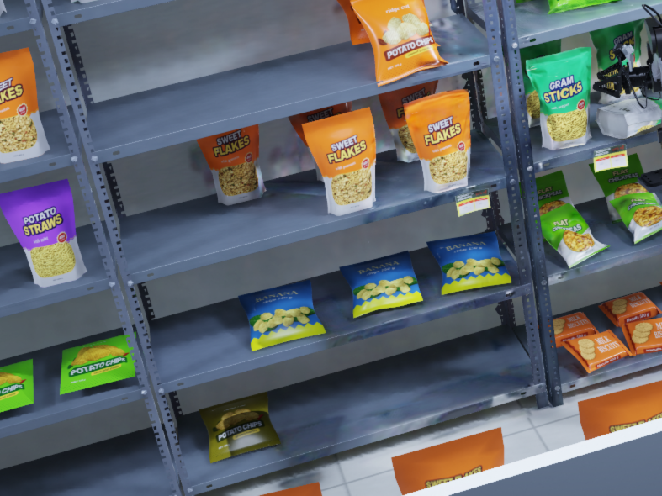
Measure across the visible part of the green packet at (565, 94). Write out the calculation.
Actual size ≈ 28.0 cm
Edge pixels: (557, 53), (576, 146)
Size in pixels = sqrt((576 - 557)^2 + (146 - 53)^2) = 95 px
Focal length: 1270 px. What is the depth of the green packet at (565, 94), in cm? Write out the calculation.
Depth = focal length * actual size / size in pixels = 1270 * 28.0 / 95 = 374.3 cm
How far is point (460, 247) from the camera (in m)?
3.896
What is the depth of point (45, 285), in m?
3.452
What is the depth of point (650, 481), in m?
1.878
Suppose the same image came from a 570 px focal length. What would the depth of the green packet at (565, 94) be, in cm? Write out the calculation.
Depth = focal length * actual size / size in pixels = 570 * 28.0 / 95 = 168.0 cm
